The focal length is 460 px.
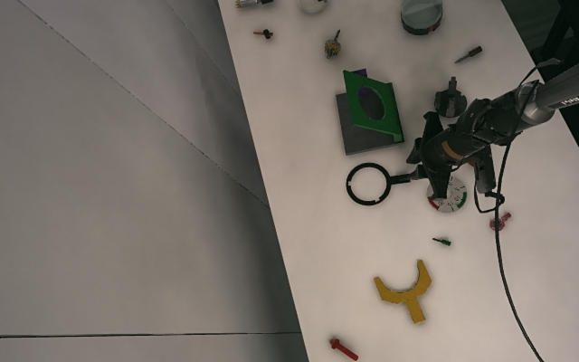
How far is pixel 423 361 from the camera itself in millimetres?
841

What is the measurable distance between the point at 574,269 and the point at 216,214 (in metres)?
0.684

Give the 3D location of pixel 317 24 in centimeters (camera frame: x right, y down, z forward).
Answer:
(6.6, -37.3, 110.8)

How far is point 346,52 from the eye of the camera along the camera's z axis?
106.6 centimetres

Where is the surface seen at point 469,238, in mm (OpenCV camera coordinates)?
(344, 109, 884)

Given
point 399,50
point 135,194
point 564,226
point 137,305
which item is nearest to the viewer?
point 137,305

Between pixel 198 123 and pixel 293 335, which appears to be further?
pixel 293 335

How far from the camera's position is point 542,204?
870 mm

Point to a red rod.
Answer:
[351, 355]

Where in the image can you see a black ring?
[389, 180]

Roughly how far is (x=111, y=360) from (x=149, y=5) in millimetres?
771

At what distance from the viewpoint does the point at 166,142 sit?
2.778 ft

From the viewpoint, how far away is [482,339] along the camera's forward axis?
2.718 feet

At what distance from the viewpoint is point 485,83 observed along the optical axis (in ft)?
3.165

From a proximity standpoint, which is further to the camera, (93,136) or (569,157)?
(569,157)

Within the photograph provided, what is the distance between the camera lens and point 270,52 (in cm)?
111.8

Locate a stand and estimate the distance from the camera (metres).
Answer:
(366, 133), 0.982 metres

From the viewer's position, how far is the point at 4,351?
0.373 metres

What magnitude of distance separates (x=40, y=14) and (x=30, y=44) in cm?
6.4

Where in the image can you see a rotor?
(336, 48)

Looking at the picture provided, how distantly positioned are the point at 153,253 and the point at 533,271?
2.176ft
